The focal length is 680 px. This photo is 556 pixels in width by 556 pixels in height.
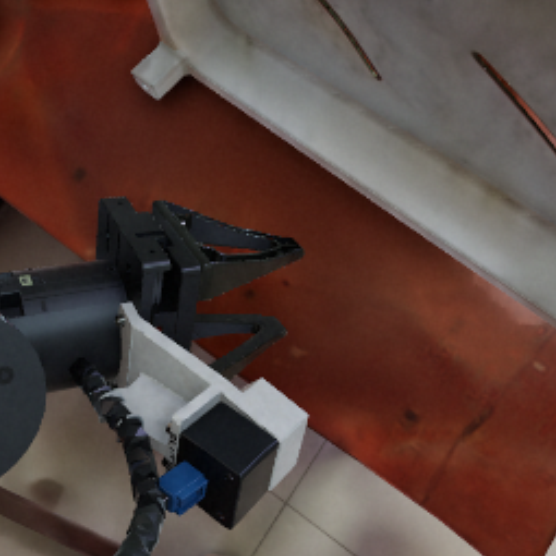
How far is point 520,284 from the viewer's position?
0.42 m

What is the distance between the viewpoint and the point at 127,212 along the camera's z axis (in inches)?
12.24

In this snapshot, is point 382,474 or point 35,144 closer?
point 382,474

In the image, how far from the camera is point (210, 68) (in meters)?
0.49

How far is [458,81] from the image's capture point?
1.222 feet

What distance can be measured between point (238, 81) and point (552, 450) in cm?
32.7

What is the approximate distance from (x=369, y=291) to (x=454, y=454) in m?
0.12

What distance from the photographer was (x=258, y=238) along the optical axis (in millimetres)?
352

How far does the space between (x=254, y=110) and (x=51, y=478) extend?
0.70 meters

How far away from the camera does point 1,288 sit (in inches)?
11.09

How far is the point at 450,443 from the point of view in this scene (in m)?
0.48

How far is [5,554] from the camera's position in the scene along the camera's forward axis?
0.95 metres

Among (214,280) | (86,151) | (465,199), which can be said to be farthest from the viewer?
(86,151)

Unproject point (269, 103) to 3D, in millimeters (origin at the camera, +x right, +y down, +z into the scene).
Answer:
(-6, -125, 476)

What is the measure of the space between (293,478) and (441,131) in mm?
654

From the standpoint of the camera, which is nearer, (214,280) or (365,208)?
(214,280)

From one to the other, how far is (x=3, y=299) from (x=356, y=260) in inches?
10.96

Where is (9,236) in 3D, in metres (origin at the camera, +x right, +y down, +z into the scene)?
(-0.416, -0.065, 1.021)

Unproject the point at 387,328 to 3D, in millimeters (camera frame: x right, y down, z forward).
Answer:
(75, 33, 493)

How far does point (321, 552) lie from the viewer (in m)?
0.95

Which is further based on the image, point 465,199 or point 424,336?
point 424,336

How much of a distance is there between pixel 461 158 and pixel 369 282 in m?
0.11

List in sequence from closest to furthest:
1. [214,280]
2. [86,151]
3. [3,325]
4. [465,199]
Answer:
[3,325]
[214,280]
[465,199]
[86,151]
